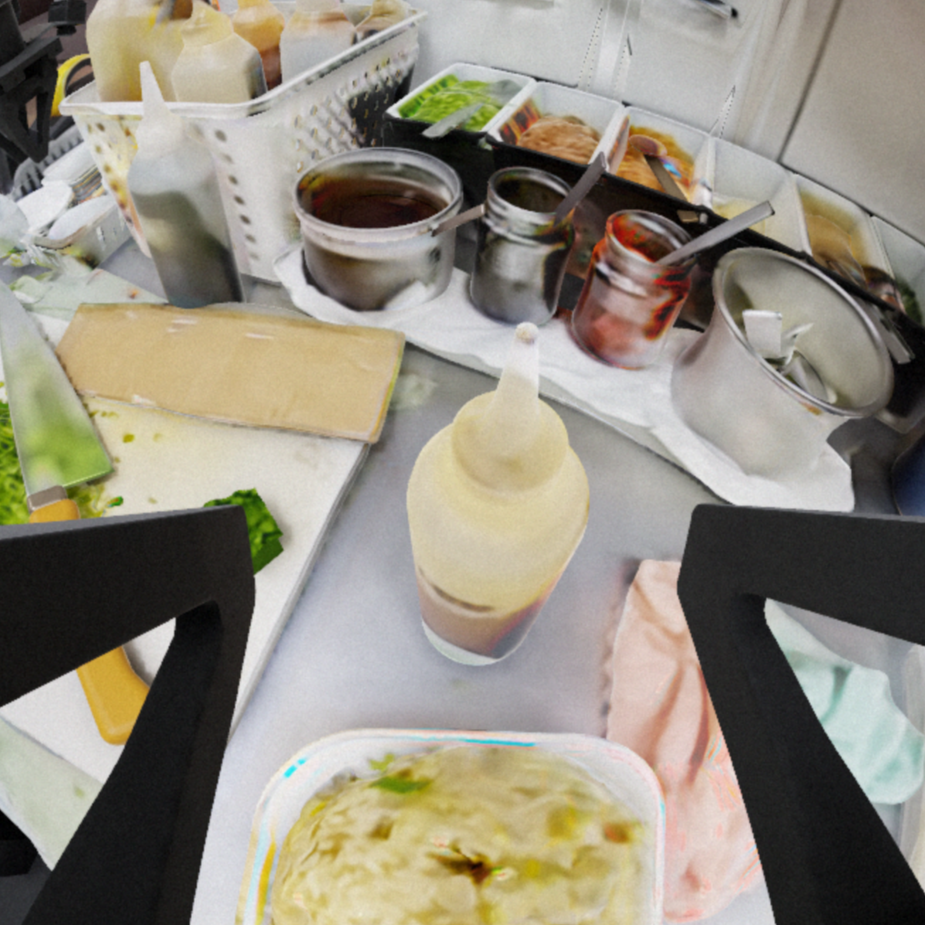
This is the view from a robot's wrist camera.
Is the closest approach of the TCP's axis to the squeeze bottle located at (465, 502) within 0.9 cm? (yes/no)
Answer: no
Sideways adjustment for the large knife located at (41, 408)? Give it in centimetres. No need to be exact.
Answer: 23 cm to the left.
Which way is the metal spoon handle located at (740, 220) from the fingertips, left or right, and how far? Give it in centimetres. No need to be exact.
Answer: 17 cm to the right, roughly.
Check whether the end effector's approach axis comes within 5 cm of the spot at pixel (227, 425). (yes/no)
Answer: no
Left or right of the claw is the flat brown cardboard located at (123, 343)?
Answer: Left.
how far r the fingers from the chunky yellowish food
Give it in centimetres. No need to be exact.
Answer: About 15 cm.
Say how far the tool tip is from the spot at pixel (669, 384). Give it in centimetres. No need to be exact.
Answer: About 31 cm from the spot at pixel (669, 384).
